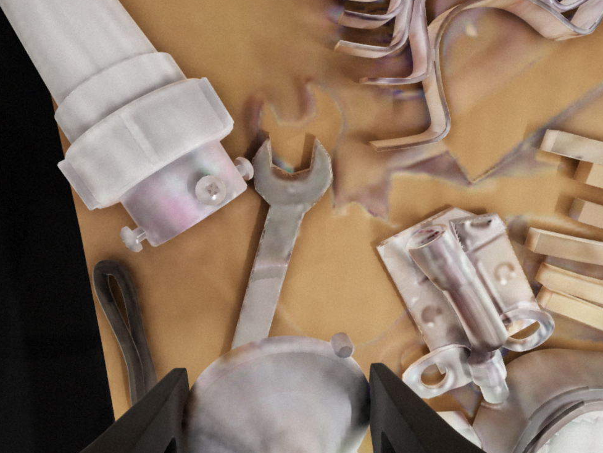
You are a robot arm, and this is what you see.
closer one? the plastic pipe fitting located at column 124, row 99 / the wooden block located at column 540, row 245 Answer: plastic pipe fitting
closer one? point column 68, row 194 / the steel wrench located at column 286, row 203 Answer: steel wrench located at column 286, row 203
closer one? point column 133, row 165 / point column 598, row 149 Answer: point column 133, row 165
